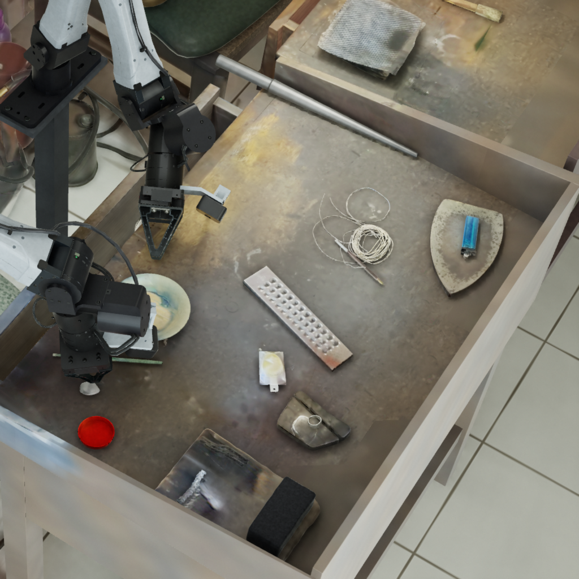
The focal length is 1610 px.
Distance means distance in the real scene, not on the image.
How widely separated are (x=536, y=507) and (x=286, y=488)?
1.168 m

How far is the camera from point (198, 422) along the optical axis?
2.312 m

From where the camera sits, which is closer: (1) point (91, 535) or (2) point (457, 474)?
(1) point (91, 535)

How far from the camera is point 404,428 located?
234.5 cm

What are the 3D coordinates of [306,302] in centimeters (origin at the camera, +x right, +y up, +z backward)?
(2.6, -1.9, -245.9)

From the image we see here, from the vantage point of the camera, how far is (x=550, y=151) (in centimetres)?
268.1

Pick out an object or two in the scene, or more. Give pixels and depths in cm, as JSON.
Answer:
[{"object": "grey mesh mat", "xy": [394, 30], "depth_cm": 275.4}, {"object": "grey steel ring mandrel", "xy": [337, 116], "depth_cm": 266.9}, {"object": "blue lighter", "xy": [471, 237], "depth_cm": 254.6}, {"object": "iron shaped plate", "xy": [467, 273], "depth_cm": 251.5}, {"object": "perforated metal plate", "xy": [267, 292], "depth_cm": 245.4}, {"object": "red saucer", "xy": [101, 433], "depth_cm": 227.9}]

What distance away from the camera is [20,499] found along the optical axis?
2.385m

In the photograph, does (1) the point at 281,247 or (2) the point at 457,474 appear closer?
(1) the point at 281,247

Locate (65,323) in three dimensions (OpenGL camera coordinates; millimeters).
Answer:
(-294, -44, -2110)

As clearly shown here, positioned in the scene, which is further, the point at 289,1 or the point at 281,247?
the point at 289,1

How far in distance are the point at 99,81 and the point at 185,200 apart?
129.7 centimetres

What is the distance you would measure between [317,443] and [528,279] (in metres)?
0.461

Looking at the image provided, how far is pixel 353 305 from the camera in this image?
246.5 cm

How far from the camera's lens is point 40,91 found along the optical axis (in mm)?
2631

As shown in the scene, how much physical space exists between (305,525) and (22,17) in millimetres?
2020

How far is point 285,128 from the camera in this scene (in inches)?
104.80

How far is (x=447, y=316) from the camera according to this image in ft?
8.114
